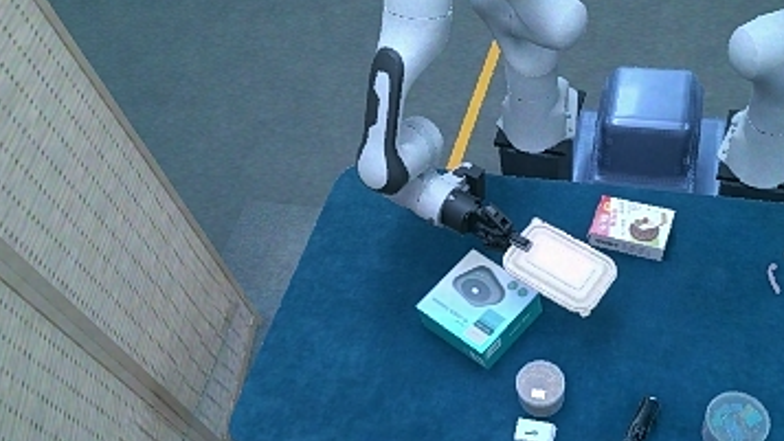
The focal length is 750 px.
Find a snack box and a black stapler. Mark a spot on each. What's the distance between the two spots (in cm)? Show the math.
Snack box: pixel (653, 233), depth ≈ 149.5 cm
Black stapler: pixel (646, 420), depth ≈ 127.0 cm
Offset across the image ≈ 33.5 cm
Depth offset = 149.5 - 127.0 = 22.5 cm
Distance = √(offset across the image² + depth offset²) = √(33.5² + 22.5²) = 40.4 cm
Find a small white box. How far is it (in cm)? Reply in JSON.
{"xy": [530, 435], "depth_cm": 131.7}
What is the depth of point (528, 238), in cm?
136.7
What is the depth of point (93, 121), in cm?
157.7
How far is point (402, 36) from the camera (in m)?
1.183
